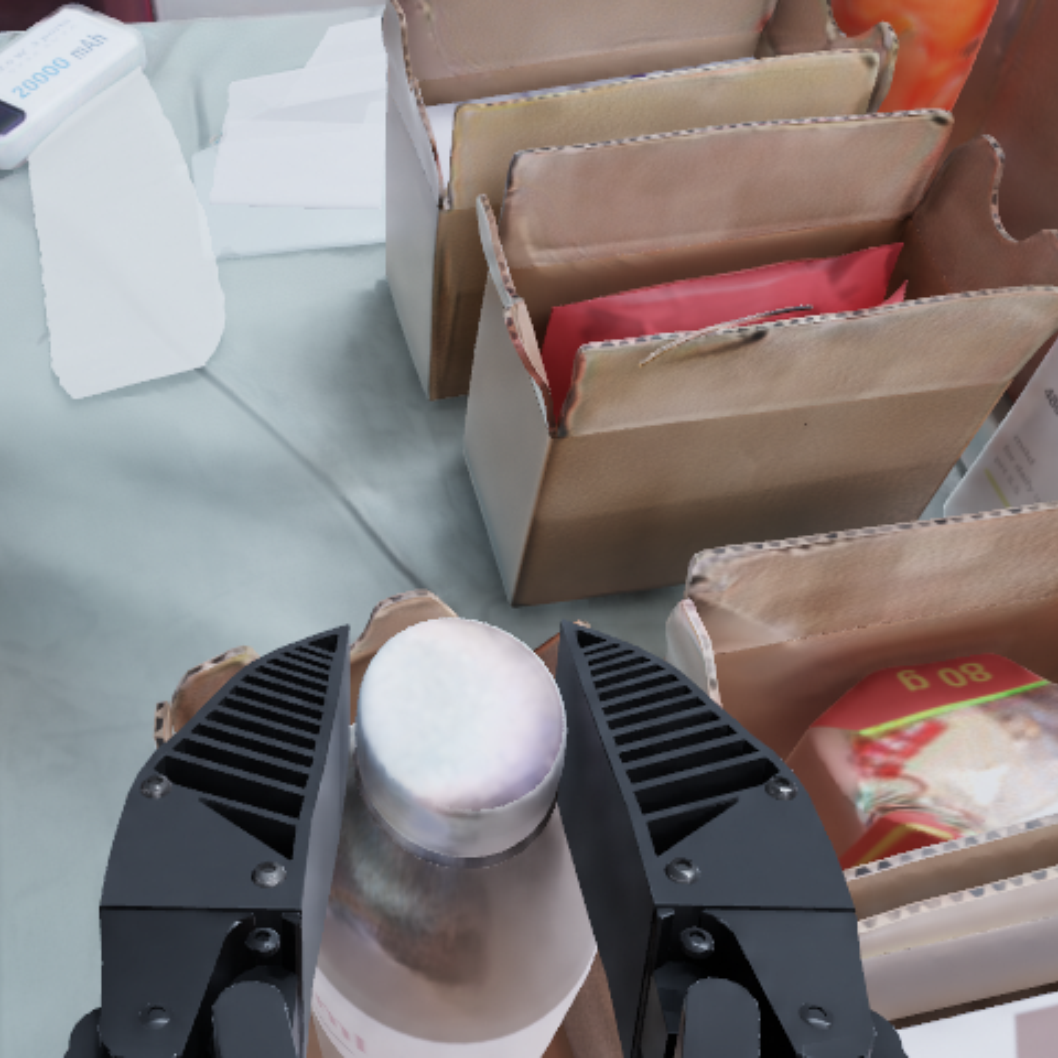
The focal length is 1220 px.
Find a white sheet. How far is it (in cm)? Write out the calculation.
Position in the image: (111, 329)
Edge pixels: (39, 248), (204, 210)
Size in the image = sqrt((204 - 39)**2 + (248 - 210)**2) = 169 px
Real size ~ 10.4 cm
Depth = focal length * real size / size in the image = 1220 * 10.4 / 169 = 75.1 cm
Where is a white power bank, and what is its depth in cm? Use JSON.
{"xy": [16, 91], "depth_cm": 80.1}
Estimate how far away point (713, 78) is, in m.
0.563
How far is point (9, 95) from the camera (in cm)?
79.9
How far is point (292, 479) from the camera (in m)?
0.663
